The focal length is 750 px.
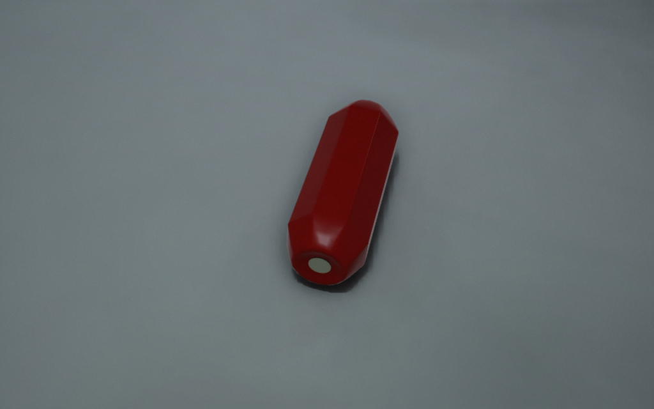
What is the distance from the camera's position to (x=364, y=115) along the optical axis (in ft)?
0.61

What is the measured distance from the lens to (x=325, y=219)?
0.537 feet

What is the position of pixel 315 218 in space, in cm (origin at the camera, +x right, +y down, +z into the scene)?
(-0.3, 0.3, 16.4)

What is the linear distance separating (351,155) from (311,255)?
0.091 ft

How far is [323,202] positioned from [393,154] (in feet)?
0.10

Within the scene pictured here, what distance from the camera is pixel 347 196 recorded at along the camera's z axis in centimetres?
16.8

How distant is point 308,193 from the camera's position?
6.78 inches

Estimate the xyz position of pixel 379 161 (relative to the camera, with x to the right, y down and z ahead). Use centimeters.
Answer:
(1.3, -1.0, 18.1)

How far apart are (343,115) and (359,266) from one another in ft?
0.13

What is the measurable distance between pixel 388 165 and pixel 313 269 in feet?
0.11

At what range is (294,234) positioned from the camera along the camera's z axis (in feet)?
0.55

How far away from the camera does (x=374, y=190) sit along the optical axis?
0.576ft

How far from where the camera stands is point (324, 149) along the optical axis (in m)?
0.18

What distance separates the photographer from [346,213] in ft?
0.54

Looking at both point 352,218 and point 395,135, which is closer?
point 352,218

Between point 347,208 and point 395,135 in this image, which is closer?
point 347,208

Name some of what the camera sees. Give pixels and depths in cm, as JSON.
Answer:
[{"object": "red rod", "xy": [338, 211], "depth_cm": 16.5}]
